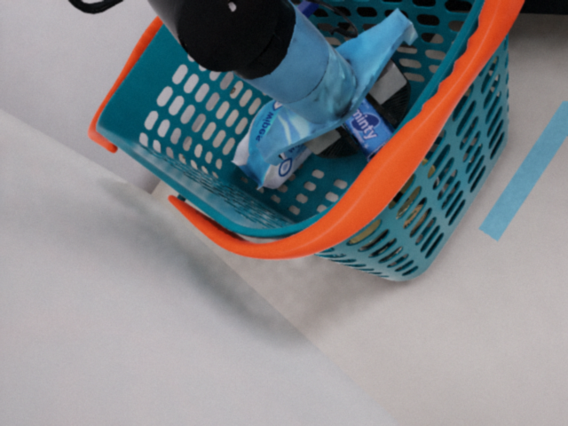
Is the distance from the camera to the spot at x=406, y=242 greater than the distance to the teal basket @ x=365, y=207?
A) No B) Yes
=> B) Yes
Along the viewing direction, how far away is the spot at x=285, y=306?
A) 78.4 centimeters B) 42.3 centimeters
=> B) 42.3 centimeters
What depth would a depth sensor at the camera report for the spot at x=103, y=43?
A) 53.7 centimeters B) 75.2 centimeters
=> A) 53.7 centimeters
Estimate how far from the lens the spot at x=367, y=318 is.
A) 36.7 centimeters B) 60.3 centimeters
=> A) 36.7 centimeters
Distance, the spot at x=61, y=6 to the teal basket @ x=365, y=207?
A) 297.6 centimeters B) 91.6 centimeters C) 165.1 centimeters D) 50.8 centimeters
=> D) 50.8 centimeters
